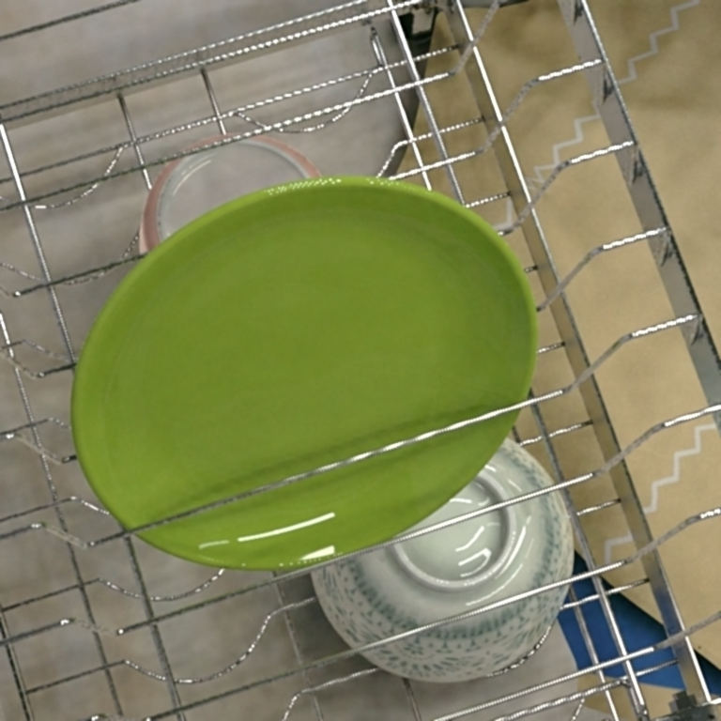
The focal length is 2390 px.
The depth of the silver dish rack at pixel (660, 234) is 77 centimetres.
Of the two, point (198, 12) and point (410, 207), the farther is point (198, 12).
Of point (504, 80) and point (121, 462), nearest the camera position is point (121, 462).
Given point (229, 346) and point (56, 574), the farther one from the lens is point (56, 574).
From the viewpoint of this photo, point (554, 561) is 102 centimetres away.
